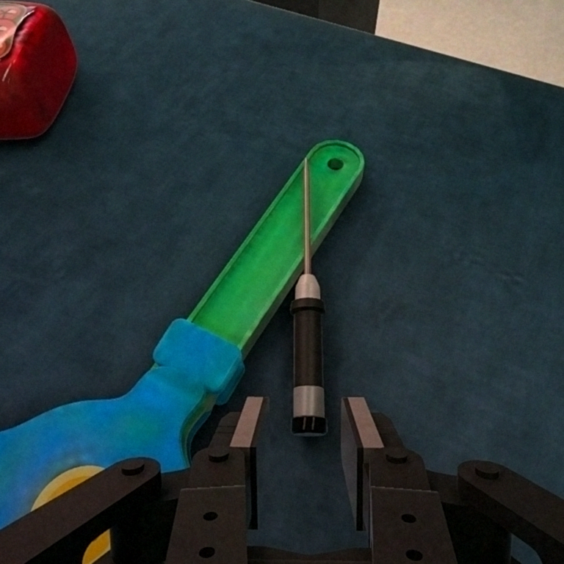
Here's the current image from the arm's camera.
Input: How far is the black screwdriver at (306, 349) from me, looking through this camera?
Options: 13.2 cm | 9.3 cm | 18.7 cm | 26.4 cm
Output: 18.7 cm
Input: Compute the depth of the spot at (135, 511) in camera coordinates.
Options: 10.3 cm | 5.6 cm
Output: 10.3 cm
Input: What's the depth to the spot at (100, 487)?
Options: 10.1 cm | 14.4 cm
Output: 10.1 cm
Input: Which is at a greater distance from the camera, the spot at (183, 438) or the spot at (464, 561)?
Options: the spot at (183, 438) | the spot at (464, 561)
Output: the spot at (183, 438)
